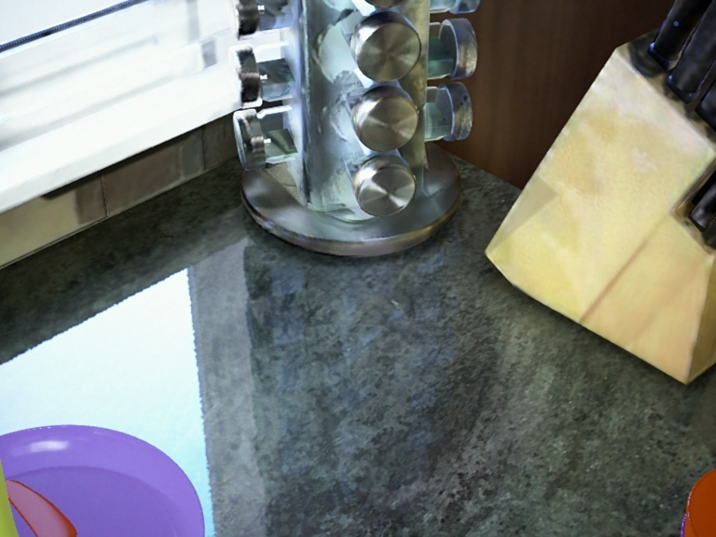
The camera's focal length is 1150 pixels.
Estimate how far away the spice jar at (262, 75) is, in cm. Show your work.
Actual span ≈ 4.3 cm
Opposite edges: (258, 44), (267, 101)
Span in pixels = sqrt((267 - 258)^2 + (101 - 44)^2) = 58 px
Distance from the camera = focal length * actual span / span in pixels = 1150 * 4.3 / 58 = 85.3 cm
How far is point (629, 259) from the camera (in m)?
0.76
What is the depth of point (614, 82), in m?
0.70
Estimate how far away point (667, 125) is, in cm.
68.5
